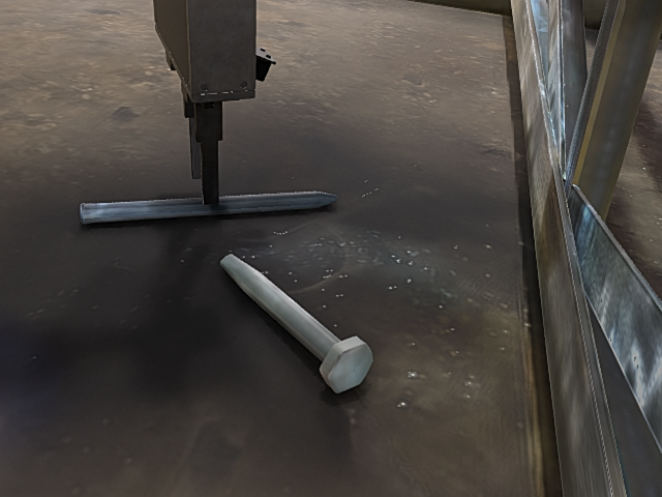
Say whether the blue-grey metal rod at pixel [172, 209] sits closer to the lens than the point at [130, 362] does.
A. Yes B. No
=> B
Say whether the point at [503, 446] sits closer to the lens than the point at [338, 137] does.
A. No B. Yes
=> B
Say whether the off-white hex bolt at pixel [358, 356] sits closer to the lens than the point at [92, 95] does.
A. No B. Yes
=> B
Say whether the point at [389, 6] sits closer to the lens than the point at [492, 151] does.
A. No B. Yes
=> A
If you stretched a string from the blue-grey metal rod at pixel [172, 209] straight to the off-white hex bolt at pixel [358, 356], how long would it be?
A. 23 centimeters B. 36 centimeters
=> A
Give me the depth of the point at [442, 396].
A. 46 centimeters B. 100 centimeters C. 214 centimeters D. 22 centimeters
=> A
